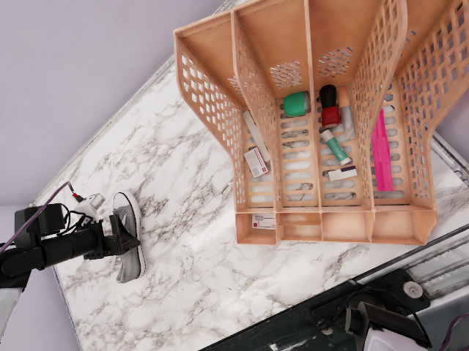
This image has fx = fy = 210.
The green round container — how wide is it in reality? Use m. Roughly 0.055 meters
